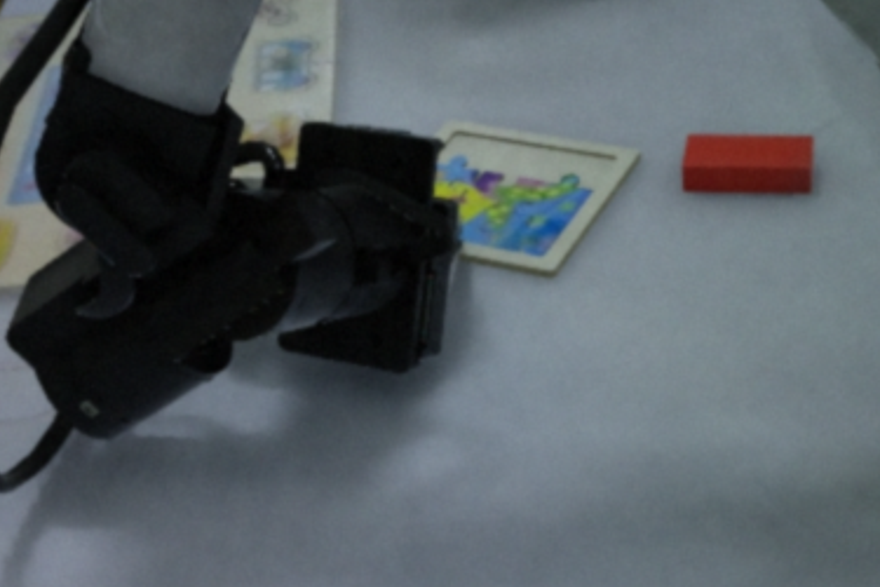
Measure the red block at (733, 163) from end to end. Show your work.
Real span ≈ 6.1 cm
Edges: (683, 162), (814, 165)
Apparent span = √((814 − 683)² + (165 − 162)²) = 131 px
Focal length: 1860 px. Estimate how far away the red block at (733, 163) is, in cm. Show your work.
Distance = focal length × real span / apparent span = 1860 × 6.1 / 131 = 86.6 cm
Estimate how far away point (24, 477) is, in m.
0.745
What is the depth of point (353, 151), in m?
0.792
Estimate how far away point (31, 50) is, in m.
0.646
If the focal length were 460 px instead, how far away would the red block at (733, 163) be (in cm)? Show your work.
Distance = focal length × real span / apparent span = 460 × 6.1 / 131 = 21.4 cm
